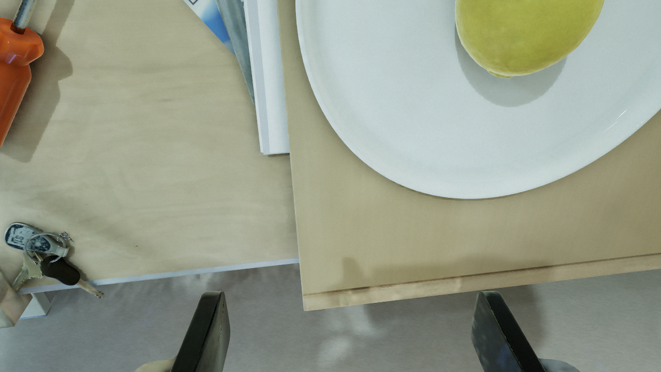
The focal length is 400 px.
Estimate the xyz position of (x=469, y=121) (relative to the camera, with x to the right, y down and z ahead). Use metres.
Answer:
(0.095, -0.044, 0.276)

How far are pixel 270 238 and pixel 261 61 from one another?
158 mm

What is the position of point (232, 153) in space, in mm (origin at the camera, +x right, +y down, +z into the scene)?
(-76, -25, 312)

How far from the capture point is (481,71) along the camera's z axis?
0.848ft

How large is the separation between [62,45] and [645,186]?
0.450 m

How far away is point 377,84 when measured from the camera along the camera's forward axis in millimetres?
254

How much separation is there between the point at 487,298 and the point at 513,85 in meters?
0.183

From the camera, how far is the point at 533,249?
1.180 feet

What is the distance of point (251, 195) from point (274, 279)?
228 mm

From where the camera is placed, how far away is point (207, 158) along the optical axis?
0.311 meters

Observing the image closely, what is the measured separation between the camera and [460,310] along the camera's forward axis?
480 mm

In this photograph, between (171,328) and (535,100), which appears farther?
(171,328)

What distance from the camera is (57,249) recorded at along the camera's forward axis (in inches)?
12.95

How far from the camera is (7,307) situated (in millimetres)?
343

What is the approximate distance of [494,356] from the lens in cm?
12.3

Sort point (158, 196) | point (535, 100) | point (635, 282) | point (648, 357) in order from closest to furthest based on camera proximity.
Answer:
point (535, 100) → point (158, 196) → point (648, 357) → point (635, 282)

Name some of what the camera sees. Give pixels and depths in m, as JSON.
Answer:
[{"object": "keys", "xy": [34, 245], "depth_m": 0.326}]
